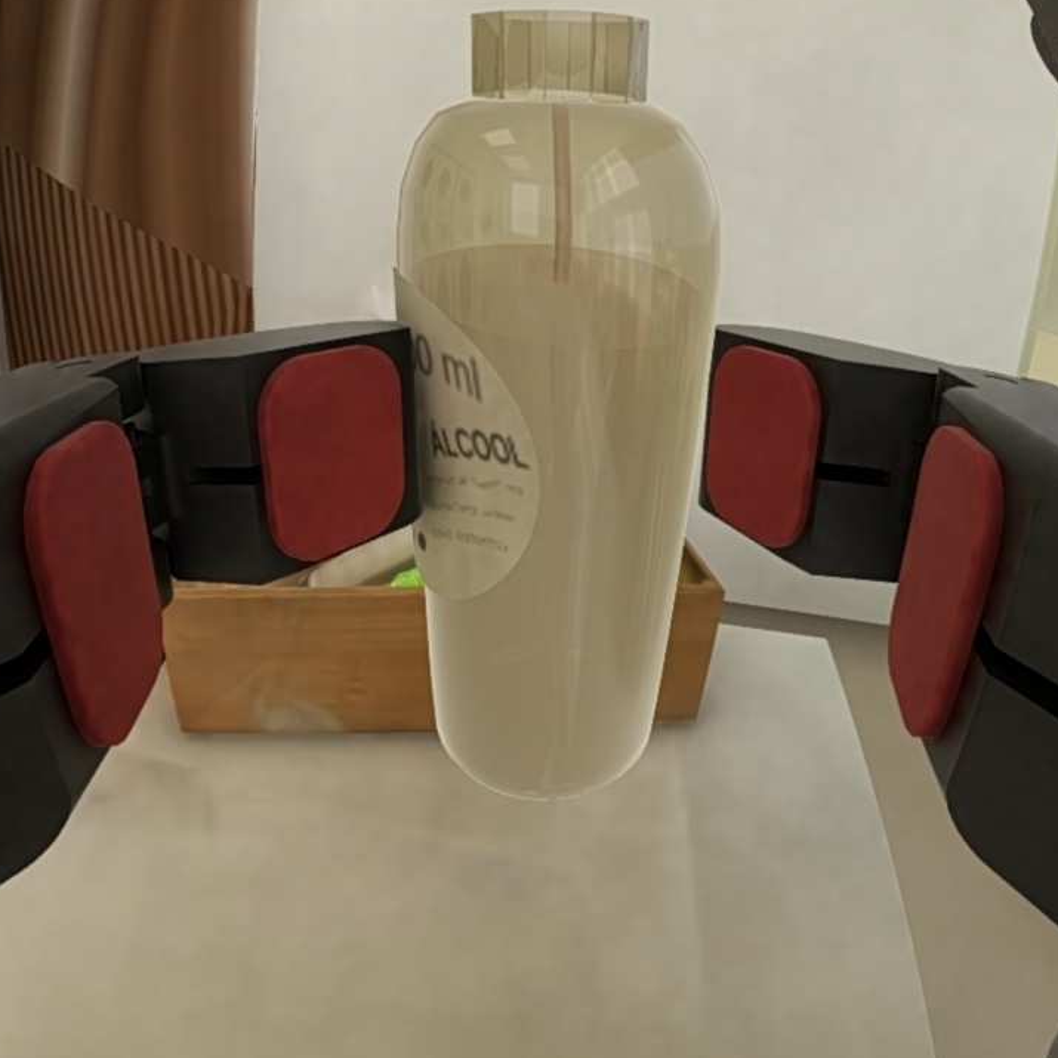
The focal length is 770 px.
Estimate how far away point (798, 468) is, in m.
0.12
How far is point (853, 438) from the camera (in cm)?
11.5
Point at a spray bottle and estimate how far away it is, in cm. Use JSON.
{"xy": [583, 452], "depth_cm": 13.4}
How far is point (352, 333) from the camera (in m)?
0.12
